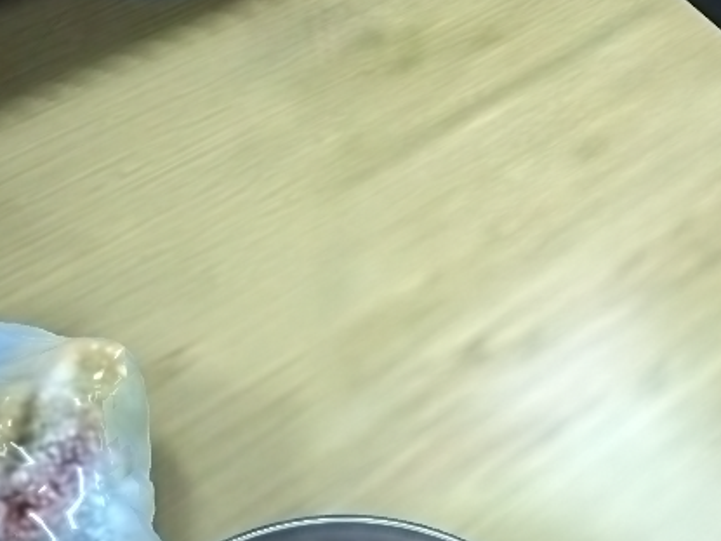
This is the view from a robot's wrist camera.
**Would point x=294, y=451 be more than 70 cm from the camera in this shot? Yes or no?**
No

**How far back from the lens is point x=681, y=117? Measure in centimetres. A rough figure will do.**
The depth is 38 cm.

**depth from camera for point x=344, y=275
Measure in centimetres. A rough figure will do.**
The depth is 34 cm.

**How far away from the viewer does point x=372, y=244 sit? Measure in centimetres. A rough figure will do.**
It's roughly 35 cm from the lens.

